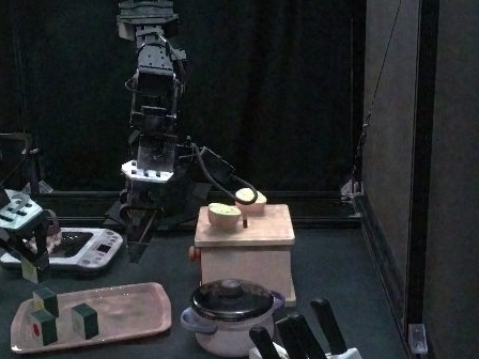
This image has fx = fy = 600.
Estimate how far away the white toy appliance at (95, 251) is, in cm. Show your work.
Actual size ≈ 10.4 cm
Endpoints: (59, 251), (119, 251)
Size in the image = 119 − 59 = 60 px
Distance from the camera = focal length × actual size / size in the image = 600 × 10.4 / 60 = 104.0 cm
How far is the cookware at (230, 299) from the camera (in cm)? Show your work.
Actual size ≈ 11.2 cm
Endpoints: (189, 299), (273, 299)
Size in the image = 273 − 189 = 84 px
Distance from the camera = focal length × actual size / size in the image = 600 × 11.2 / 84 = 80.0 cm
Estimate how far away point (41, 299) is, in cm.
87.4
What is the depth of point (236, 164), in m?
1.39
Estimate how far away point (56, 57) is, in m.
1.34
